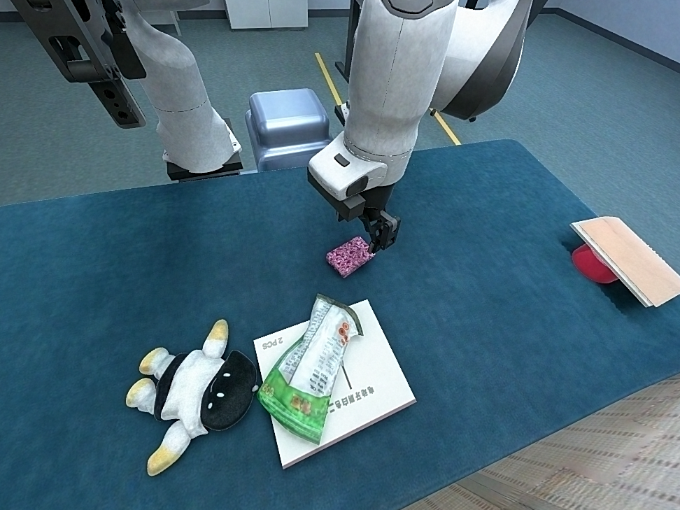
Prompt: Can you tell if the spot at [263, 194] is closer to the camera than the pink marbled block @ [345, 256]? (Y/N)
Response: N

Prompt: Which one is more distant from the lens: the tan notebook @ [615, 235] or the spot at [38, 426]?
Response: The tan notebook @ [615, 235]

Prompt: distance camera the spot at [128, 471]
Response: 336 millimetres

